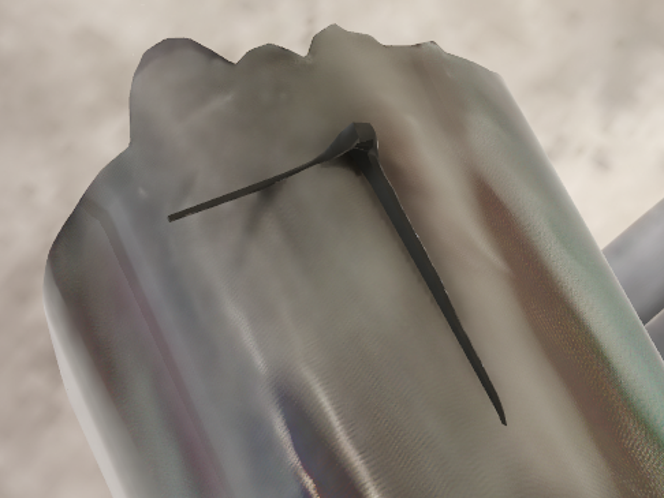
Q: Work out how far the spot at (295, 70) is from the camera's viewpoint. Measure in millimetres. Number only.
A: 498
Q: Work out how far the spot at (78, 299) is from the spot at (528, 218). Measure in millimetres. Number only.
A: 123
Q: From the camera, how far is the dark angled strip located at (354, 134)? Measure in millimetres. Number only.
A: 480
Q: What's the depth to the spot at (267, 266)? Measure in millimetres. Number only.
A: 480
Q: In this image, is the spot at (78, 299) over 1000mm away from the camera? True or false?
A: False
